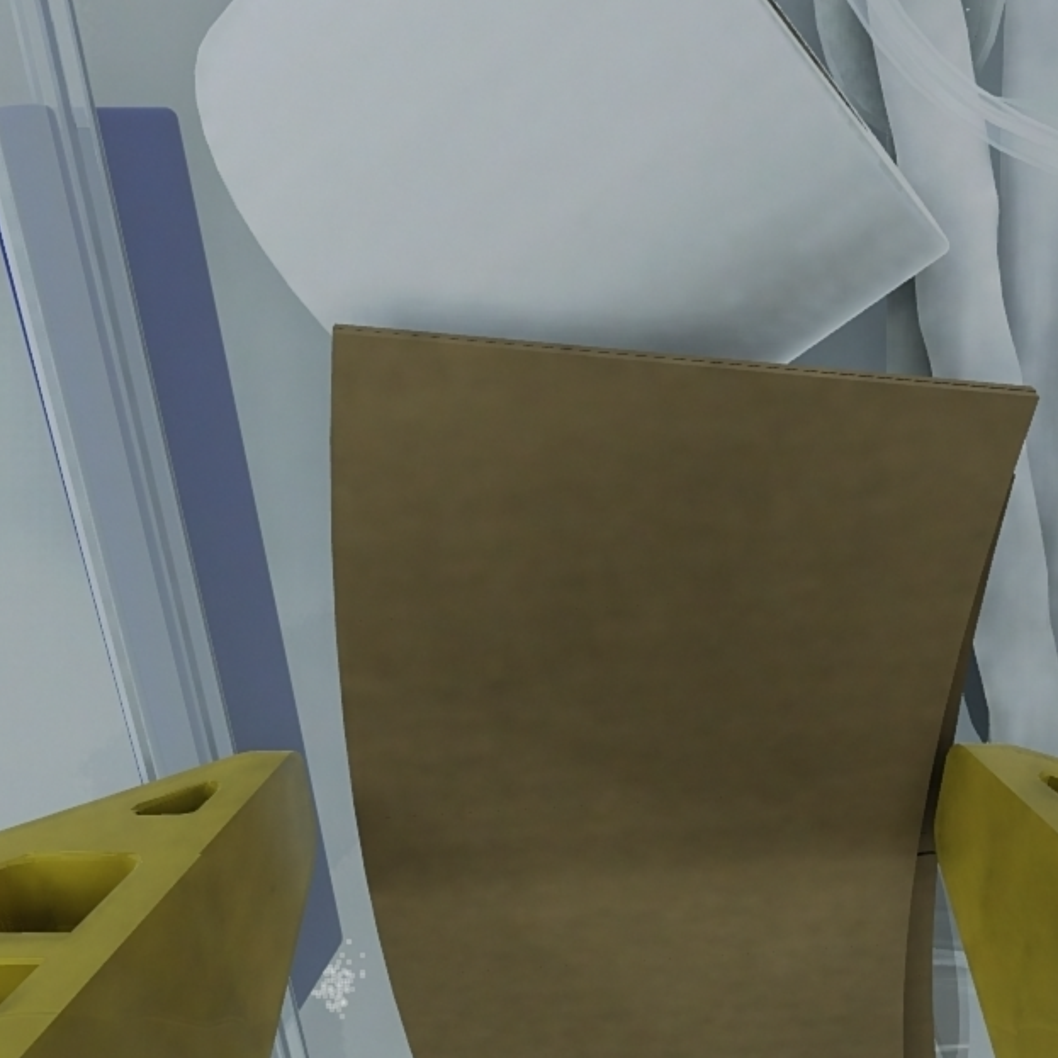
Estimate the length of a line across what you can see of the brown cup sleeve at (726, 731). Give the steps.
Physical size ≈ 5.7 cm
Endpoints: (341, 697), (935, 750)
Apparent size = √((935 - 341)² + (750 - 697)²) = 596 px
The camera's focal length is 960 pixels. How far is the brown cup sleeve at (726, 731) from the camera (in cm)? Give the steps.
Depth = focal length × physical size / apparent size = 960 × 5.7 / 596 = 9.2 cm
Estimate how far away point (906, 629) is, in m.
0.087
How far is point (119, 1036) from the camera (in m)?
0.061
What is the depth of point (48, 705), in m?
0.200
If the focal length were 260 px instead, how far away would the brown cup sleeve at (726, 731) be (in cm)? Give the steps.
Depth = focal length × physical size / apparent size = 260 × 5.7 / 596 = 2.5 cm
